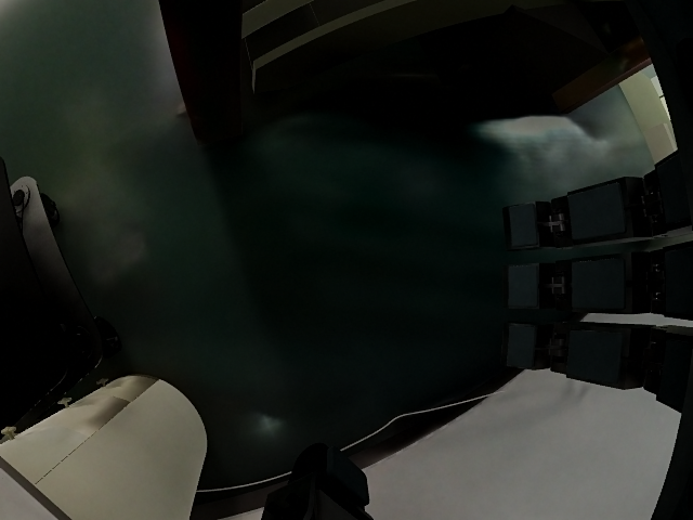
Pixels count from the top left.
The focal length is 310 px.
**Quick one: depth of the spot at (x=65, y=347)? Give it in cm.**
Around 43.2 centimeters.

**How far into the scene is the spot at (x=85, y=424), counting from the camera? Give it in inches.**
It's roughly 14.8 inches from the lens.

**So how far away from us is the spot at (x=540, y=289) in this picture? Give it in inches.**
I'd say 5.6 inches.

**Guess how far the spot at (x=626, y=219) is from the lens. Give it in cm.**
I'd say 9.4 centimeters.

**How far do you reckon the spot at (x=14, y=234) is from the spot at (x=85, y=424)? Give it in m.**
0.446 meters

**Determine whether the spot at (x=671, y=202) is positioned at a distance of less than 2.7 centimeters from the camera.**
No

